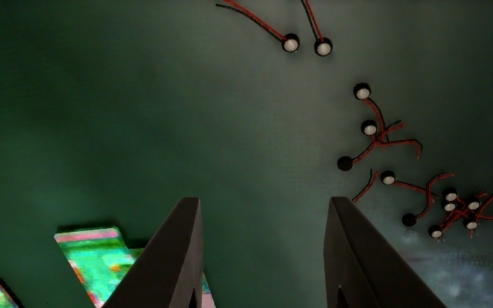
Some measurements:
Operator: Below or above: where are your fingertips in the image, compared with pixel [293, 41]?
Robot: The fingertips appear below pixel [293, 41] in the image.
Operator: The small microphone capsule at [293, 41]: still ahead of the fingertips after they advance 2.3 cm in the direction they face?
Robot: yes
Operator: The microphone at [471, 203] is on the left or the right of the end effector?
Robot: Hmm, right.
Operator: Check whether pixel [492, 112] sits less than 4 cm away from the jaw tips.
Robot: no
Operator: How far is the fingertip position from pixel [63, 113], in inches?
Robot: 2.5 in away.
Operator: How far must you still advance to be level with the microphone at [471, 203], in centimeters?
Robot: Around 3.9 cm forward.
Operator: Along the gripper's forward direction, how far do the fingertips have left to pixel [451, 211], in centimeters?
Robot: 4.2 cm.
